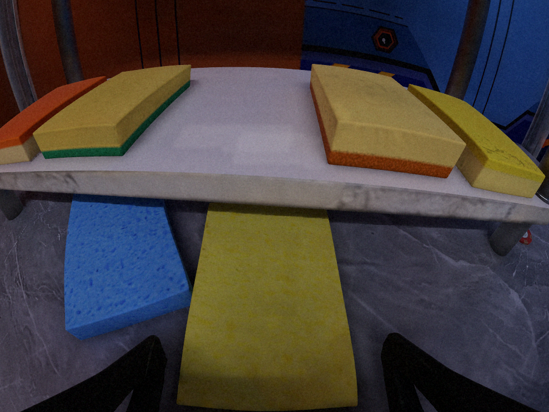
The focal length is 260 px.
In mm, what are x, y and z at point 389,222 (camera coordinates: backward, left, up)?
(-178, -87, -13)

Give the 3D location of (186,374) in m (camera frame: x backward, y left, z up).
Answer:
(-0.084, 0.036, -0.069)

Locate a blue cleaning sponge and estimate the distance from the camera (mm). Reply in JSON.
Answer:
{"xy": [108, 245], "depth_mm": 129}

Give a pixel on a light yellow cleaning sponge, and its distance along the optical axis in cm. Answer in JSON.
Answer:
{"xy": [375, 108], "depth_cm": 11.2}

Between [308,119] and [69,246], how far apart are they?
0.172 metres

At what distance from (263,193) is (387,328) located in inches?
3.89

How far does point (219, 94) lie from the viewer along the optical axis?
176 millimetres

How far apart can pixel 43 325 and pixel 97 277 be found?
0.058 m

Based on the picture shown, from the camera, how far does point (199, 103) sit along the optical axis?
0.533ft

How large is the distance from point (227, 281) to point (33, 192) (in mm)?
244

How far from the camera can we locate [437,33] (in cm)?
30.0

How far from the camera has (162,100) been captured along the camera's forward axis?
0.147 meters

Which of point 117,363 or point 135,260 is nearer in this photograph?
point 117,363

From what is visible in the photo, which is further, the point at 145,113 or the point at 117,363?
the point at 145,113

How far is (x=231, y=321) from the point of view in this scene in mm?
105

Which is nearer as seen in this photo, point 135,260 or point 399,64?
point 135,260

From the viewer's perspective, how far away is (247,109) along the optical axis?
154mm

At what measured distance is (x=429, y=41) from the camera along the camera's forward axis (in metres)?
0.312

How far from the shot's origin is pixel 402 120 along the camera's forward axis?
0.104 meters
